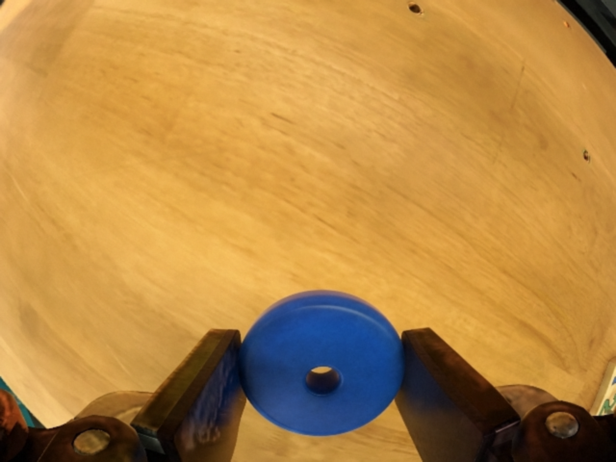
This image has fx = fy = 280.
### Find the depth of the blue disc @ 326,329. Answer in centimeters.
5.4 cm.

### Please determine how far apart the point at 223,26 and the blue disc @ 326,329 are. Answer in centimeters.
16.0 cm.

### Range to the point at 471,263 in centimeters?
12.9 cm.

